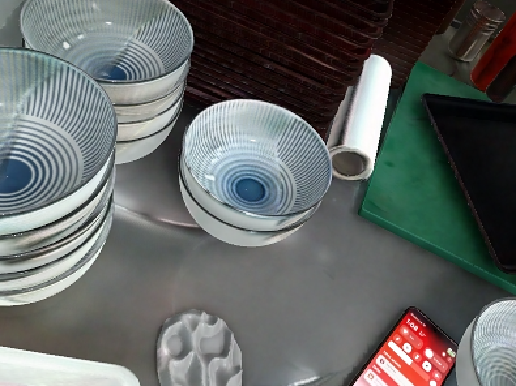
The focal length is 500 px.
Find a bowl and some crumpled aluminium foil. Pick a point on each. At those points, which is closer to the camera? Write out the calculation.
Bowl: pixel (231, 178), depth ≈ 55.5 cm
Crumpled aluminium foil: pixel (207, 360), depth ≈ 46.5 cm
Depths: 46.5 < 55.5
Answer: crumpled aluminium foil
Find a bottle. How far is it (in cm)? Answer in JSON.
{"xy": [500, 93], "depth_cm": 75.0}
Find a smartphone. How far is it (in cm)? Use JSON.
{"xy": [399, 385], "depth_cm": 50.5}
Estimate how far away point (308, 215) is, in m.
0.508
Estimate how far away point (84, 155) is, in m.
0.402
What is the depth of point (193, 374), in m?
0.458
